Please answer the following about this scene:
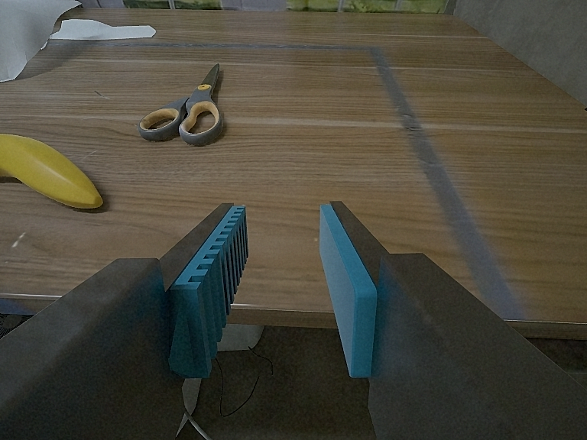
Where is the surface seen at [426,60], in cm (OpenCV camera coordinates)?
(21.2, -25.3, 45.3)

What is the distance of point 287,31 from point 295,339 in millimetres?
911

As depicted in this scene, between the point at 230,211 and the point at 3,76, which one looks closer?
the point at 230,211

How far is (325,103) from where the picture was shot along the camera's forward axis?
0.347 meters

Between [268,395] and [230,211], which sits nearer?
[230,211]

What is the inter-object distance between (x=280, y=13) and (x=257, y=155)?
57.0 centimetres

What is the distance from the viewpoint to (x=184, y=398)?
77.8cm

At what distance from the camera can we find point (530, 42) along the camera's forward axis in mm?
438

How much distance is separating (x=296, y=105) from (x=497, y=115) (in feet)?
0.770

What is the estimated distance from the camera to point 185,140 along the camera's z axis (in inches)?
10.97

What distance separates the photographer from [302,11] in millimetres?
674

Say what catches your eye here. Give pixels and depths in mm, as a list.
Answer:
- yellow toy banana (54, 181): 206 mm

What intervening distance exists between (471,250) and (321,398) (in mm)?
872

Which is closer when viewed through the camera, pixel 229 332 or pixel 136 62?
pixel 136 62

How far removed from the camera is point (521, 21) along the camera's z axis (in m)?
0.459

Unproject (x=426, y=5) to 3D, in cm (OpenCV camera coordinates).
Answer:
(30.4, -49.2, 65.3)

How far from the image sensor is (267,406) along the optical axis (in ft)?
2.855

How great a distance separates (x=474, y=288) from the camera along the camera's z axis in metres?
0.177
